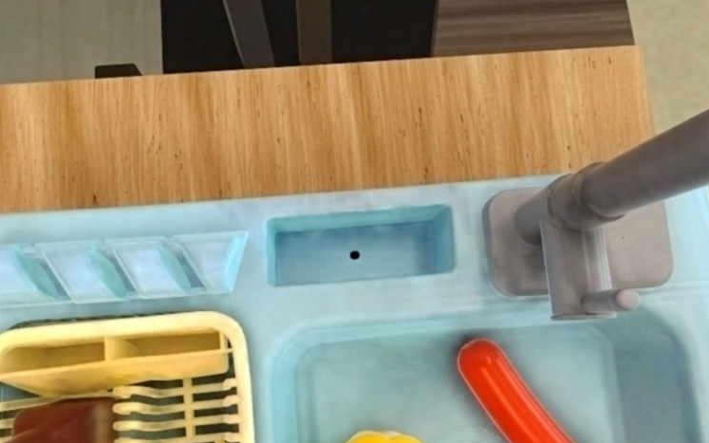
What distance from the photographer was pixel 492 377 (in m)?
0.292

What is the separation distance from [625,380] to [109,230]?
0.292 m

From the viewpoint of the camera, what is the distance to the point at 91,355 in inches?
11.25

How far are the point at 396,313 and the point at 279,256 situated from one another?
0.078m

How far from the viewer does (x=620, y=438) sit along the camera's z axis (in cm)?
31.5

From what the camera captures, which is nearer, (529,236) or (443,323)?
(529,236)

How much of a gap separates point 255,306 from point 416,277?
8.1 cm

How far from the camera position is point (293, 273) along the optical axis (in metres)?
0.305

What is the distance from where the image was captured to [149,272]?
242mm

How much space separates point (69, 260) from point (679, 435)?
1.017ft

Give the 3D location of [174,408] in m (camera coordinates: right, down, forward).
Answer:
(-0.097, 0.100, 0.281)

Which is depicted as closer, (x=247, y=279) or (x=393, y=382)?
(x=247, y=279)

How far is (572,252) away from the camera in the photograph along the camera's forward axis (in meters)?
0.227

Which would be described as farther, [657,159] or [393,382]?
[393,382]

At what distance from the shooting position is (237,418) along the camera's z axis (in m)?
0.246

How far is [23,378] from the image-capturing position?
246 millimetres

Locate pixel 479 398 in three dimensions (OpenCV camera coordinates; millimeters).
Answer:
(69, 98, 299)
